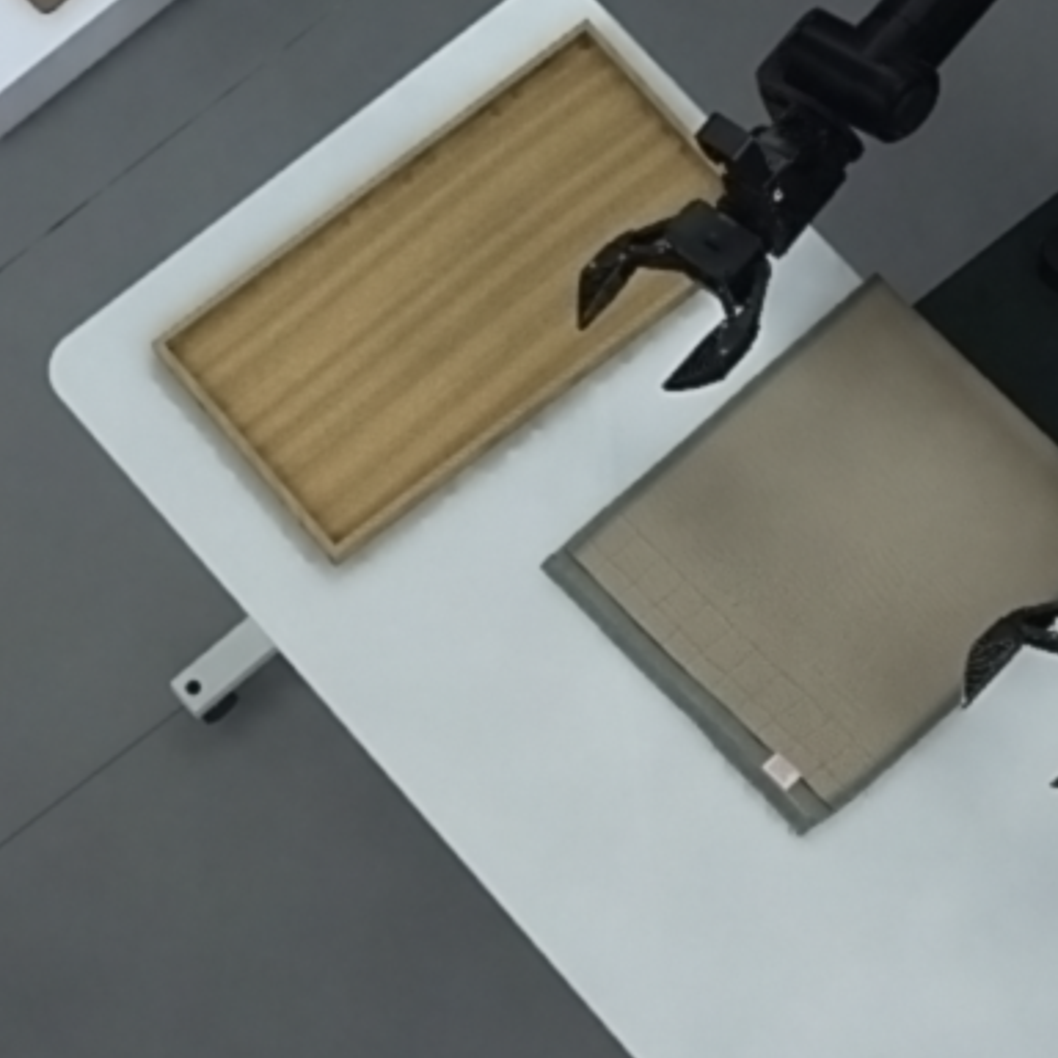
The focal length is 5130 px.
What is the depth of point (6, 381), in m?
5.349
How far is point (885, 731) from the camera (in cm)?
432.6
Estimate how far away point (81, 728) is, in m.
5.203
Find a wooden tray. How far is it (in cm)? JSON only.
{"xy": [450, 130], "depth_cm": 454.3}
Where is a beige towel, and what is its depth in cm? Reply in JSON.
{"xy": [847, 590], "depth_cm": 437.7}
